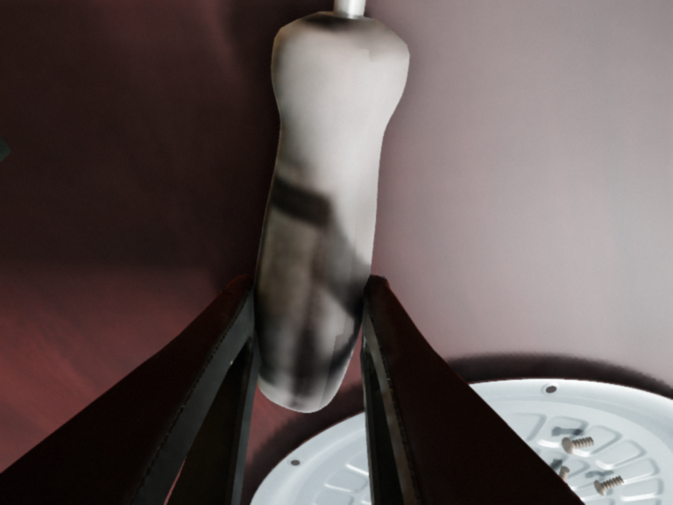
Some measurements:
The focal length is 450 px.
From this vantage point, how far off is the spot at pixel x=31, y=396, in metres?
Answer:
Roughly 0.145 m.
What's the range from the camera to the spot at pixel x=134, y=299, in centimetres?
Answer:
Around 12.3 cm.
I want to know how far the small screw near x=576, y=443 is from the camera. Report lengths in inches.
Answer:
The small screw near x=576, y=443 sits about 5.9 in away.
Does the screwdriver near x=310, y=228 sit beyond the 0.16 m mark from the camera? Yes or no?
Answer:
No
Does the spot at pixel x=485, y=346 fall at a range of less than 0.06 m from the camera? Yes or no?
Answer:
No
